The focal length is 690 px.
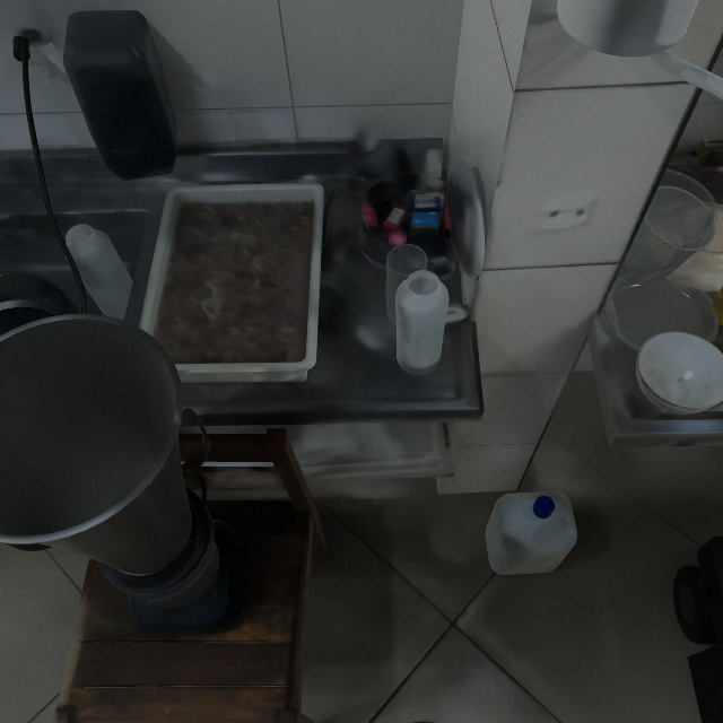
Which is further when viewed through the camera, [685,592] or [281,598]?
[685,592]

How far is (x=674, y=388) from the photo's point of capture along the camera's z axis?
3.502ft

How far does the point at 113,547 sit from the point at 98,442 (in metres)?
0.207

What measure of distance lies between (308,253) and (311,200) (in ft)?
0.406

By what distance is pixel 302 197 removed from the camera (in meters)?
1.237

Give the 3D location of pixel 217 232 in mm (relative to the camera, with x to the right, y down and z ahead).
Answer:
(-252, -226, 1205)

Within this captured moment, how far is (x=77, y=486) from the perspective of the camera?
1.012 m

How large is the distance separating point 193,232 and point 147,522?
56.1 centimetres

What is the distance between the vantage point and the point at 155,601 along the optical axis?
3.935 feet

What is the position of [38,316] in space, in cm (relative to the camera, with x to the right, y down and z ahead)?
(-55.2, -7.6, 117.9)

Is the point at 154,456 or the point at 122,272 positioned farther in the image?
the point at 122,272

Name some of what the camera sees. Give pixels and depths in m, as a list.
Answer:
- grey blender jug (61, 384): 0.900 m
- white bowl (678, 385): 1.069 m
- white canister (551, 528): 1.500 m

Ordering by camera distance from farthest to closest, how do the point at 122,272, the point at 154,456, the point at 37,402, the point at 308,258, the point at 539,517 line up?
the point at 539,517
the point at 122,272
the point at 308,258
the point at 154,456
the point at 37,402

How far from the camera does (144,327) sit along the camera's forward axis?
107.9 cm

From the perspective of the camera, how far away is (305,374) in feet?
3.526

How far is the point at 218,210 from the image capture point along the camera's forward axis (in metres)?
1.234

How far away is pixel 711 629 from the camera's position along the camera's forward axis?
4.920 ft

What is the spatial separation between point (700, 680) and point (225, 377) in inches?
49.09
